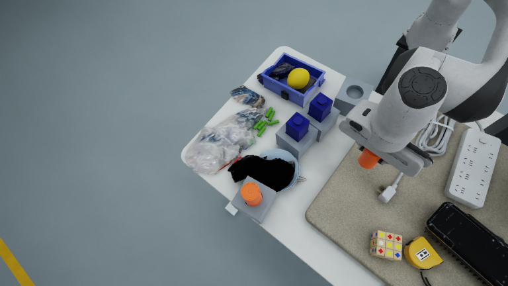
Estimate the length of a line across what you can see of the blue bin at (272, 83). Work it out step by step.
Actual size: about 17.7 cm
Edges: (270, 66), (315, 90)
Size in pixels = sqrt((315 - 270)^2 + (90 - 66)^2) = 51 px
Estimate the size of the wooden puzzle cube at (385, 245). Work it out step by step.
Actual size: about 5.9 cm
Edges: (385, 258), (387, 232)
Size in pixels = sqrt((387 - 385)^2 + (258 - 232)^2) = 26 px
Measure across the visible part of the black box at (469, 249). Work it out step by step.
Actual size: about 10.3 cm
Edges: (459, 261), (488, 229)
Size in pixels = sqrt((488 - 459)^2 + (261 - 229)^2) = 43 px
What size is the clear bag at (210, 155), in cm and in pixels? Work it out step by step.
Actual size: about 14.4 cm
Edges: (200, 172), (223, 135)
Size in pixels = sqrt((223 - 200)^2 + (172 - 135)^2) = 44 px
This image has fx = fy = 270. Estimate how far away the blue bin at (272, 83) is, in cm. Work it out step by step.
Distance = focal length * actual size / size in pixels = 270 * 17.7 / 51 = 93.7 cm
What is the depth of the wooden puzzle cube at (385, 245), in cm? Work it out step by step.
Distance = focal length * actual size / size in pixels = 270 * 5.9 / 26 = 61.3 cm
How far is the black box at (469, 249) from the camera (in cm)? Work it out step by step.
Distance = focal length * actual size / size in pixels = 270 * 10.3 / 43 = 64.7 cm
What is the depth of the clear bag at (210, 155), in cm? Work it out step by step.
Distance = focal length * actual size / size in pixels = 270 * 14.4 / 44 = 88.4 cm
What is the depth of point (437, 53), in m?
0.479
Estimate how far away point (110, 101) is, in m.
1.939
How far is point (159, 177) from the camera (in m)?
1.658
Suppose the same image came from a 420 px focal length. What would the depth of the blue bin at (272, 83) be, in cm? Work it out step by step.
Distance = focal length * actual size / size in pixels = 420 * 17.7 / 51 = 145.8 cm
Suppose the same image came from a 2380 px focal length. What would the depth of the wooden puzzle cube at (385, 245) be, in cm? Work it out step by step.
Distance = focal length * actual size / size in pixels = 2380 * 5.9 / 26 = 540.1 cm
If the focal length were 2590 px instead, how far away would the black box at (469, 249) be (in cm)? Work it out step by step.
Distance = focal length * actual size / size in pixels = 2590 * 10.3 / 43 = 620.4 cm
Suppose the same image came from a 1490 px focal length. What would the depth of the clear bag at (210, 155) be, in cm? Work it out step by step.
Distance = focal length * actual size / size in pixels = 1490 * 14.4 / 44 = 487.6 cm
